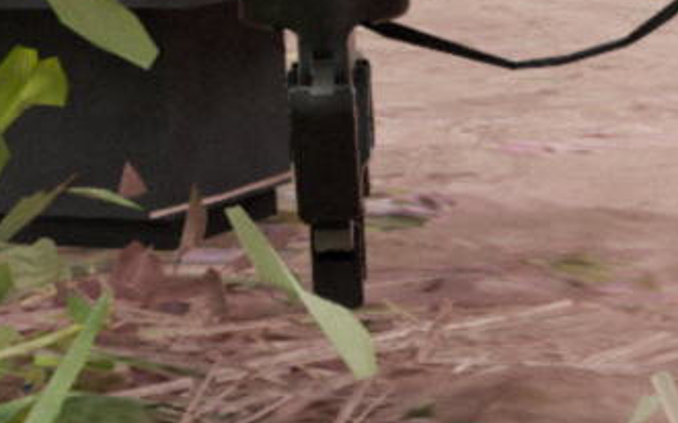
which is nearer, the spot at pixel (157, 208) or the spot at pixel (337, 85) spot at pixel (337, 85)
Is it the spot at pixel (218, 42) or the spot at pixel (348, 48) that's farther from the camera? spot at pixel (218, 42)
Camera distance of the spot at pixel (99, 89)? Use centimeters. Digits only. 142
